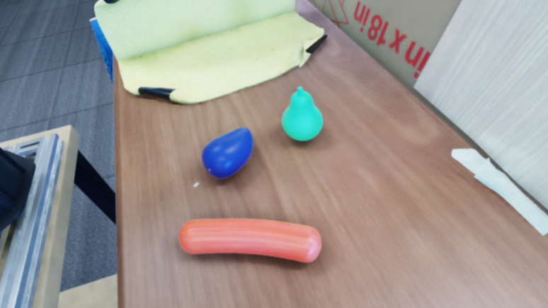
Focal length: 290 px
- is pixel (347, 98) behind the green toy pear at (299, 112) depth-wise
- yes
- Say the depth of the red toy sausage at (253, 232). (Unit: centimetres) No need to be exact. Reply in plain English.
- In camera coordinates, the red toy sausage at (253, 232) has a depth of 21 centimeters.
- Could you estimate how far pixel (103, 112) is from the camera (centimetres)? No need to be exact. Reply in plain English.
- Along the camera's viewing axis, pixel (103, 112) is 141 centimeters out.
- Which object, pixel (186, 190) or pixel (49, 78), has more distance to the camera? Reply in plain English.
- Between pixel (186, 190) and pixel (49, 78), the greater distance from the camera belongs to pixel (49, 78).
